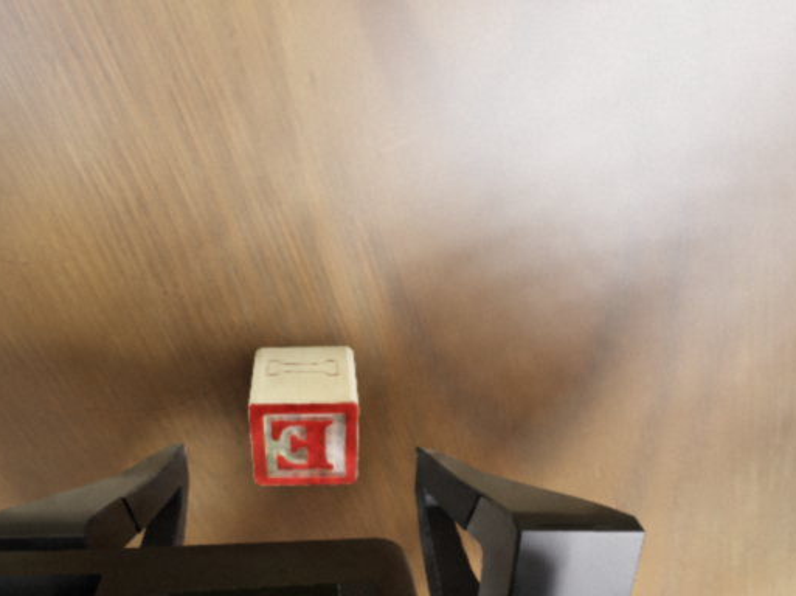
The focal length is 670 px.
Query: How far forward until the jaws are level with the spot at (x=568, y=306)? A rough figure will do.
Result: Roughly 0.03 m
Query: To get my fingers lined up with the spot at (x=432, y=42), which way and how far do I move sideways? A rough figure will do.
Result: 0.03 m right
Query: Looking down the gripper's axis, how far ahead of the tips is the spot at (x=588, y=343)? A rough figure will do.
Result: Roughly 0.03 m
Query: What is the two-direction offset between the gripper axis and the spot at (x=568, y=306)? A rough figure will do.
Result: 0.08 m right, then 0.04 m up
